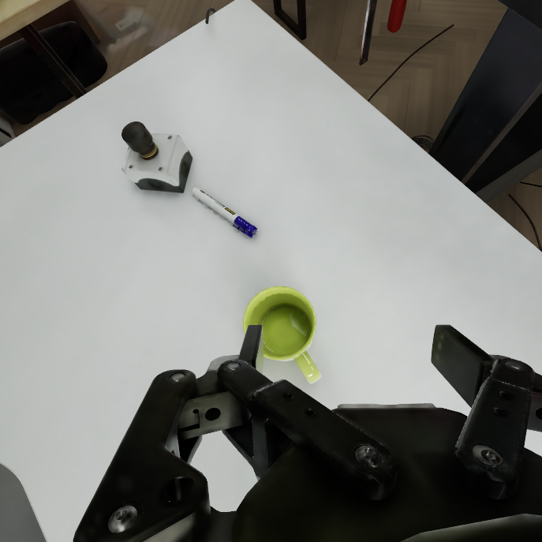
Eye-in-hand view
camera to the emergency stop button box at <171, 165> distance pls
1) 0.319 metres
2) 0.484 metres
-> 2
Relative to the camera, is the white marker at <196, 191> nearer than the yellow green cup at <280, 323>?
1) Yes
2) No
-> 2
Range to the spot at pixel <360, 485>?
1) 0.231 metres
2) 0.118 metres
3) 0.031 metres
4) 0.060 metres
-> 4
checking depth order, the spot at pixel <33, 241> or the spot at pixel <351, 396> nearer the camera?
1) the spot at pixel <33, 241>
2) the spot at pixel <351, 396>
-> 2
Please report the distance between the lens and the spot at pixel <189, 120>.
1) 1.039 metres
2) 0.578 metres
3) 0.322 metres
-> 2
The white marker at <196, 191> and the emergency stop button box at <171, 165>: distance?
1) 0.021 metres
2) 0.013 metres
3) 0.033 metres
4) 0.053 metres
-> 4
Give an estimate of the distance between the spot at pixel <360, 485> and the yellow green cup at <280, 323>.
1) 0.590 metres
2) 0.380 metres
3) 0.158 metres
4) 0.245 metres
-> 2
